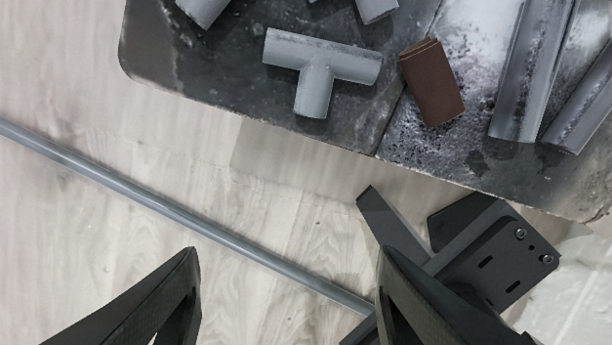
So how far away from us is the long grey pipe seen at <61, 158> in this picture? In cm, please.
46.5
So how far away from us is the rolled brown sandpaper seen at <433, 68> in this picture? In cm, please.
23.3
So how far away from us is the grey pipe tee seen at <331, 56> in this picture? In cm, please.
22.0
